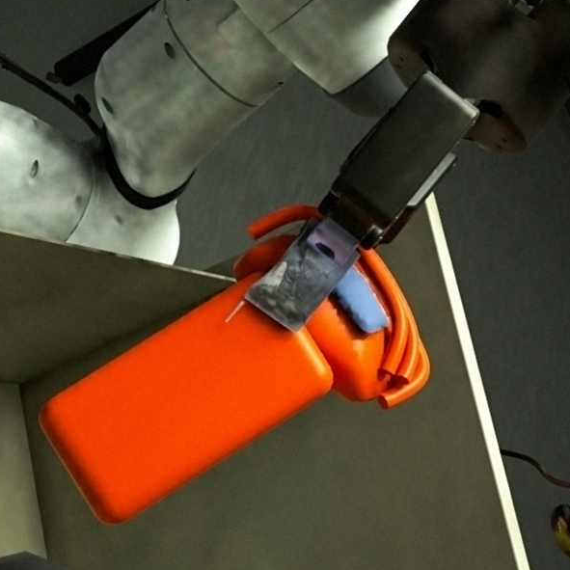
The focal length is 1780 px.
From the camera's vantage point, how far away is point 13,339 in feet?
3.144

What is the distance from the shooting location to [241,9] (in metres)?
1.225

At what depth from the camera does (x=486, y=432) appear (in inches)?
33.00

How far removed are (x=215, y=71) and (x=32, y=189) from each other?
0.172 metres

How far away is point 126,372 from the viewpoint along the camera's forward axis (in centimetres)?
68.9

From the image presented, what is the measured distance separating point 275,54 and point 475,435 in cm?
51.6

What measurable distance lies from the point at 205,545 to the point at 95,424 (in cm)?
26.3

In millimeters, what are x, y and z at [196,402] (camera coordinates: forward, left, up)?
(689, 34, -46)

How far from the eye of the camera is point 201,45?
1295 millimetres

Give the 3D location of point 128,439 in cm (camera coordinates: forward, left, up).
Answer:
(68.6, 6.0, -6.0)

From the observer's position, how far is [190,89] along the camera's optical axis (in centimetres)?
130.7

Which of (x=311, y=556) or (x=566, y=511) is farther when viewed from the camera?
(x=566, y=511)

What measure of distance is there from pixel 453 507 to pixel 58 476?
0.265 m

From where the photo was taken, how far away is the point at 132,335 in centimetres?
98.5

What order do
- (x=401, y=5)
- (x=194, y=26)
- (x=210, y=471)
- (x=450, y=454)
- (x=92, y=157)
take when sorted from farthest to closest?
1. (x=92, y=157)
2. (x=194, y=26)
3. (x=401, y=5)
4. (x=210, y=471)
5. (x=450, y=454)

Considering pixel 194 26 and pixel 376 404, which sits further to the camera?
pixel 194 26

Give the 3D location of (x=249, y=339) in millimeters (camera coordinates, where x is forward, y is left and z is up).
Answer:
(693, 14, -21)

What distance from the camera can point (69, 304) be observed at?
3.028ft

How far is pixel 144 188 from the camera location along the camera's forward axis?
1368mm

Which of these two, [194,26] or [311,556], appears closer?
[311,556]

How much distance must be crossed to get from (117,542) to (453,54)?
383 millimetres

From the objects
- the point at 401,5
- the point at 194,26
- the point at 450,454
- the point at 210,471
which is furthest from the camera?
the point at 194,26

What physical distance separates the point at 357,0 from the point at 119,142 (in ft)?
0.836
